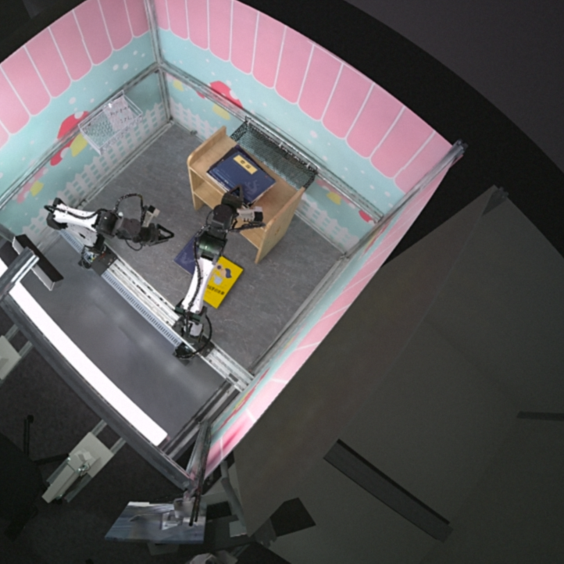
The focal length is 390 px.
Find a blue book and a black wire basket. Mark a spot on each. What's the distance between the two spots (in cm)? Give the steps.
Blue book: at (239, 164), depth ≈ 134.2 cm
Black wire basket: at (313, 175), depth ≈ 142.0 cm
Offset in the image plane ≈ 28.5 cm
Depth offset = 142.0 - 134.2 = 7.8 cm
Distance = sqrt(offset in the image plane^2 + depth offset^2) = sqrt(28.5^2 + 7.8^2) = 29.5 cm
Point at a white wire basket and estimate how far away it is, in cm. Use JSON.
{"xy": [90, 142], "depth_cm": 154.5}
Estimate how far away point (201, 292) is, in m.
1.21
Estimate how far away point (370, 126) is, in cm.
109.4
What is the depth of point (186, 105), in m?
1.80
